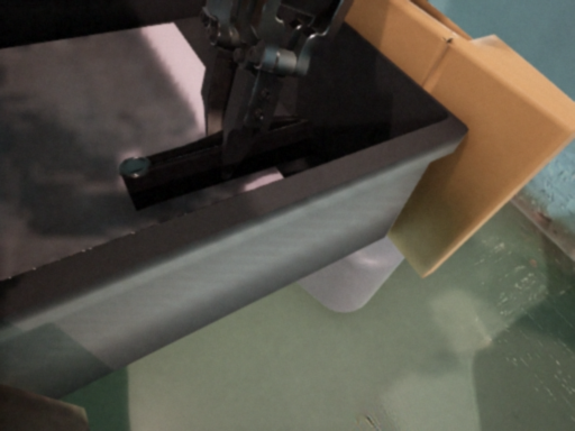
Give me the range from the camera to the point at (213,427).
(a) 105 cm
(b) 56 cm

b

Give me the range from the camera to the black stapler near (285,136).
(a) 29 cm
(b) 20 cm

b

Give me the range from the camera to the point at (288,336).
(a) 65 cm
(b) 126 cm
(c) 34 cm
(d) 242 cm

a

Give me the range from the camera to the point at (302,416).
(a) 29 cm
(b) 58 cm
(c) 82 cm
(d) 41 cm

b

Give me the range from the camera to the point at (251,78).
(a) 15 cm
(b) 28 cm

a

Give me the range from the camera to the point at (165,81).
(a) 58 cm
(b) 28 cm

b

